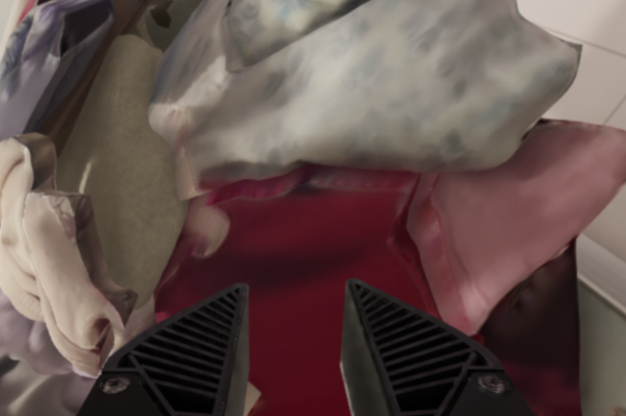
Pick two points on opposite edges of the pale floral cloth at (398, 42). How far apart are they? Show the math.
Real size ≈ 20.2 cm
Edge pixels: (156, 67), (543, 28)
Size in the image = √((543 - 156)² + (67 - 28)²) = 389 px
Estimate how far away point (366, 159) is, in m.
0.25
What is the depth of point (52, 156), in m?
0.26
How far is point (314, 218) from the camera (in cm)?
25.6
